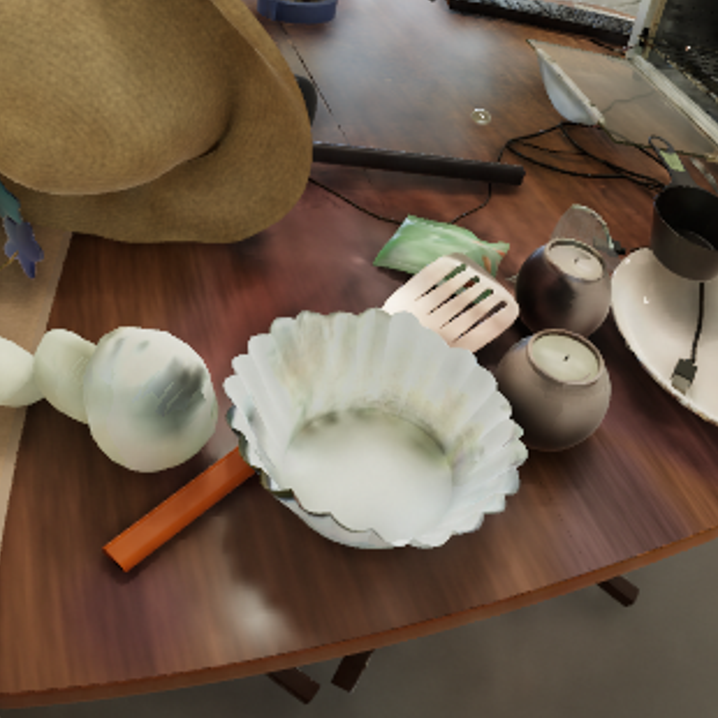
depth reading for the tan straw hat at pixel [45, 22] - 37.7 centimetres
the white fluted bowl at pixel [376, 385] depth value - 42.6 centimetres
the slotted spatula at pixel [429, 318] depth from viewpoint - 47.7 centimetres
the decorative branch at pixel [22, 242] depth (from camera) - 43.5 centimetres
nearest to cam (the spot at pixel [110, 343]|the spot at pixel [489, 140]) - the spot at pixel [110, 343]
